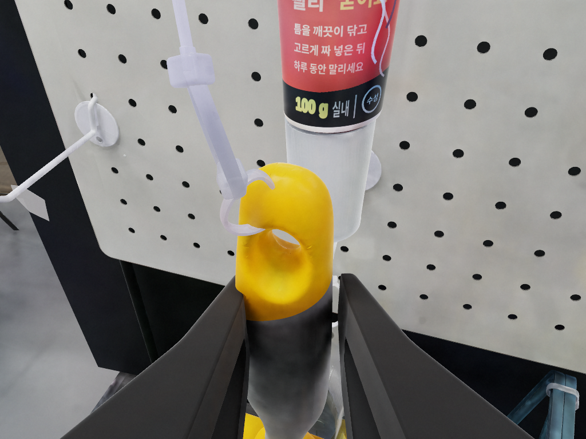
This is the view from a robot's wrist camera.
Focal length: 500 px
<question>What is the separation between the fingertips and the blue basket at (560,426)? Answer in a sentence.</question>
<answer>The gap from the gripper tips to the blue basket is around 286 millimeters.</answer>
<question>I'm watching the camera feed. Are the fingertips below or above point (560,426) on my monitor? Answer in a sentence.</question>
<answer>In the shot, the fingertips are above point (560,426).</answer>
